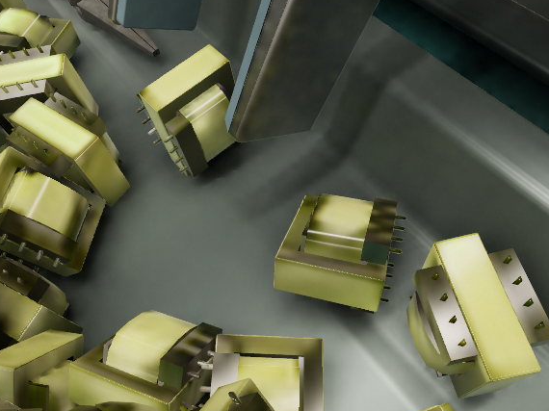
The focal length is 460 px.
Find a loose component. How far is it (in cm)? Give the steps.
Pixel: (206, 81)
Edges: (170, 71), (224, 150)
Size in pixels = sqrt((224 - 170)^2 + (150 - 71)^2) = 96 px
Actual size ≈ 2.2 cm
Depth = focal length * actual size / size in pixels = 460 * 2.2 / 96 = 10.5 cm
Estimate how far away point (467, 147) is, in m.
0.093
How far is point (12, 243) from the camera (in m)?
0.100
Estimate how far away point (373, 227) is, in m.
0.087
